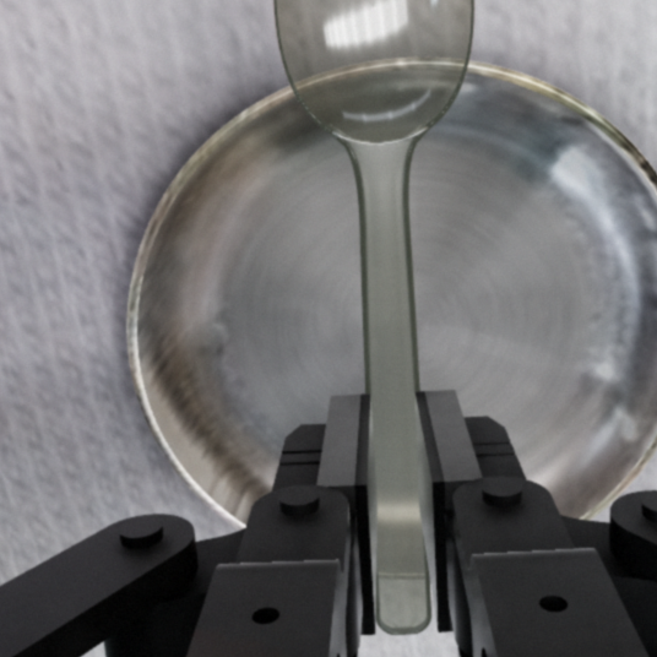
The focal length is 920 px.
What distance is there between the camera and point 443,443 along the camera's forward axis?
13.2 cm

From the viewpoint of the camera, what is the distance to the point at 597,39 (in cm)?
20.6

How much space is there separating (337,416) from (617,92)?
117mm

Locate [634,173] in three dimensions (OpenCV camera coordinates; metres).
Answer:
(0.070, -0.035, 0.206)

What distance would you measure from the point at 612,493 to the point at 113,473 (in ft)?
0.441

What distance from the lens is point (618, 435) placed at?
0.241 meters

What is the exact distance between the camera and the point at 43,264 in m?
0.234

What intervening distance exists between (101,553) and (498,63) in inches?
5.87

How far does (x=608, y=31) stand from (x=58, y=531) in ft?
0.650

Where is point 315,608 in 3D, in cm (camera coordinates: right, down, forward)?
(-0.1, 2.5, 8.5)

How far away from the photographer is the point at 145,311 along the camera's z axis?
0.225 meters

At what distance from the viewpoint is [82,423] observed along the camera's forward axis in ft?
0.830

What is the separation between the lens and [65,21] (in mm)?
209

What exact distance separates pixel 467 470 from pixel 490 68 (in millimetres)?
106

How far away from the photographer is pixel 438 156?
0.218m

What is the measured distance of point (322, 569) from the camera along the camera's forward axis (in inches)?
3.57

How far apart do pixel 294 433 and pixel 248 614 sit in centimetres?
6.5

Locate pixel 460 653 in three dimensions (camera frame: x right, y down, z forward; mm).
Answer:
(16, 40, 116)
